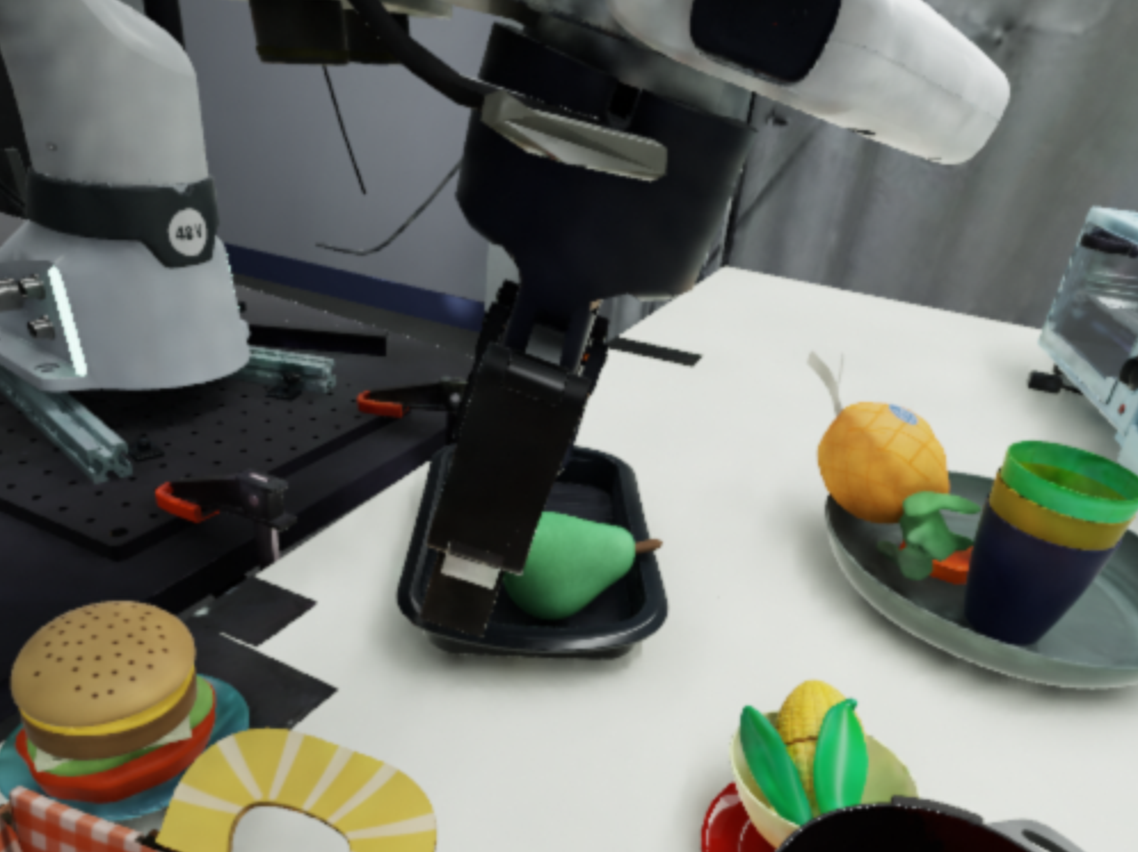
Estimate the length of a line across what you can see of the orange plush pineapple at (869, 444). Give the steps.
Physical span ≈ 18.0 cm
Edges: (809, 356), (946, 557)
Apparent span = √((946 - 809)² + (557 - 356)²) = 243 px
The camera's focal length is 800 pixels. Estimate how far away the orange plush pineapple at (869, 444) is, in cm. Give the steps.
Depth = focal length · physical span / apparent span = 800 · 18.0 / 243 = 59.3 cm
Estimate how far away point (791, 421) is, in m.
0.815
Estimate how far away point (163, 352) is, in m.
0.592
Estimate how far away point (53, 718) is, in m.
0.318
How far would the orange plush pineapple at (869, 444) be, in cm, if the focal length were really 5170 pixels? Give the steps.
Depth = focal length · physical span / apparent span = 5170 · 18.0 / 243 = 383.0 cm
